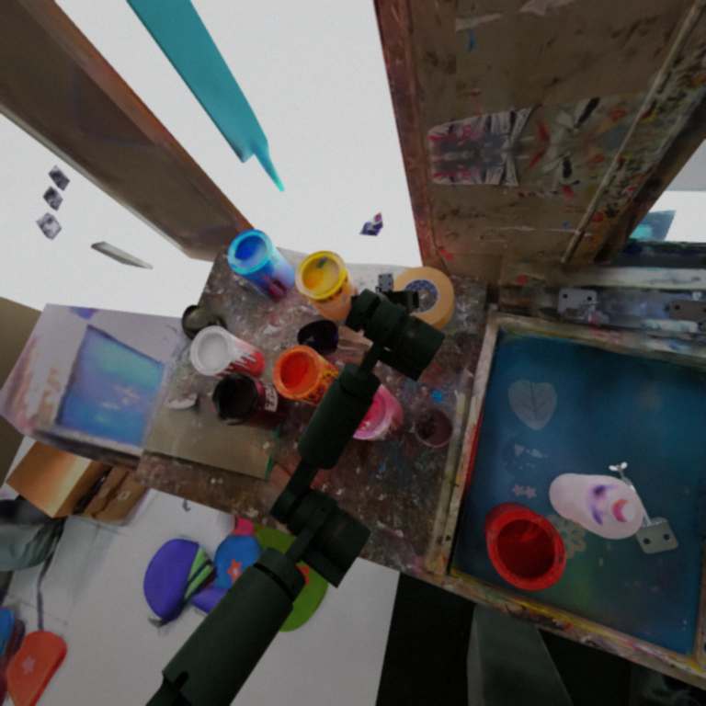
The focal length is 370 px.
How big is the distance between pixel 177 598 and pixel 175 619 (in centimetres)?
7.1

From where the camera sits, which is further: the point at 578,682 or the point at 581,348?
the point at 578,682

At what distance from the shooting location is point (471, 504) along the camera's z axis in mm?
744

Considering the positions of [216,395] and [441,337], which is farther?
[216,395]

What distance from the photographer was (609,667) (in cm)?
85.4

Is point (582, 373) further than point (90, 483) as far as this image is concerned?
No

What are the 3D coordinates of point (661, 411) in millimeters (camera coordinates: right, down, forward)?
(578, 109, 702)

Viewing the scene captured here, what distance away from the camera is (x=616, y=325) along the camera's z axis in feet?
2.407

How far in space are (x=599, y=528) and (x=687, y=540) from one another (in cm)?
28.9

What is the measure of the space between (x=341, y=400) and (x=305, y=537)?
0.191 metres

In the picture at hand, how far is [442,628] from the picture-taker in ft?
3.146

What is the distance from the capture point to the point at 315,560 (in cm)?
49.7

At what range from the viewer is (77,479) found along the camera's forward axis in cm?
138.3

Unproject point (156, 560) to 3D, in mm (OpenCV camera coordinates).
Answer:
(-794, 838, 1514)

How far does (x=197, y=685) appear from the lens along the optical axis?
363 mm

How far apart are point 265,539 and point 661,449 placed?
130.4 centimetres

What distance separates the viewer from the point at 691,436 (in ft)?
2.230
